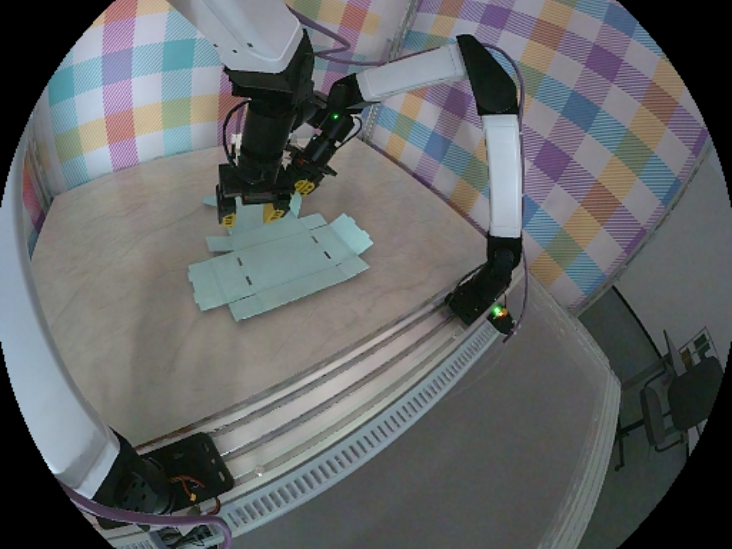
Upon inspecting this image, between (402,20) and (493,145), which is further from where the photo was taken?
(402,20)

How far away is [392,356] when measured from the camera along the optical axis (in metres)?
0.35

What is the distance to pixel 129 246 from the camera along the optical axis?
1.050ft

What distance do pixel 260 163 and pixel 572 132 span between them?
720 mm

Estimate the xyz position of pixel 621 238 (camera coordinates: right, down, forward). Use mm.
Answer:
(657, -94, 420)

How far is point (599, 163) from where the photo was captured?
410 millimetres

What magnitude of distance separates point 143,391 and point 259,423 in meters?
0.16

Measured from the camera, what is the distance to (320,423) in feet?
0.86

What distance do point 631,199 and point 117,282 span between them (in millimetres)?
1080

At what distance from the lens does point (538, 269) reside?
645 mm

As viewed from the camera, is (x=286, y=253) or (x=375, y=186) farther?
(x=375, y=186)

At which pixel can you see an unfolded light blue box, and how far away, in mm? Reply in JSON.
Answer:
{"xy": [305, 270], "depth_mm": 403}

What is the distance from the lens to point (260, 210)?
0.47 metres

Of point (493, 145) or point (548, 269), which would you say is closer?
point (493, 145)

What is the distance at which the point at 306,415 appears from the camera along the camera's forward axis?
273mm

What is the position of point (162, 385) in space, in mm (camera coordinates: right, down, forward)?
(-248, 135, 222)

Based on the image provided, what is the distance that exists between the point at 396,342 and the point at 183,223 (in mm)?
440

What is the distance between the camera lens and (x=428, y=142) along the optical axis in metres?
0.80
